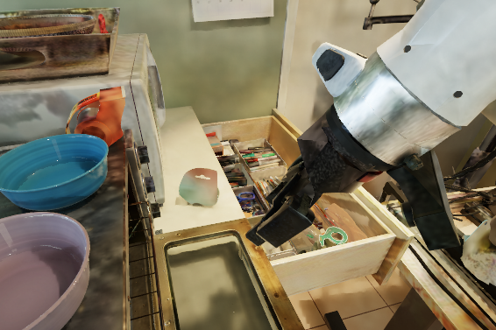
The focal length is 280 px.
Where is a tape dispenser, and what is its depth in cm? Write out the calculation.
Position in the image: (201, 193)
Endpoints: (178, 187), (217, 187)
Apparent span = 217 - 178 = 39 px
Physical span ~ 9.4 cm
Depth = focal length * physical span / apparent span = 280 * 9.4 / 39 = 67.5 cm
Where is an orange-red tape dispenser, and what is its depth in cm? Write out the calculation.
Position in the image: (92, 120)
Endpoints: (70, 113), (121, 117)
Apparent span = sqrt((121 - 70)**2 + (117 - 113)**2) = 51 px
Physical span ~ 6.5 cm
Depth = focal length * physical span / apparent span = 280 * 6.5 / 51 = 35.7 cm
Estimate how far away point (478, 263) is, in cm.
61.5
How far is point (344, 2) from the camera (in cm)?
111.3
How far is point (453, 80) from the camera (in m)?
0.174
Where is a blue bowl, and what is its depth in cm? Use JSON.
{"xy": [74, 157], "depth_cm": 35.4}
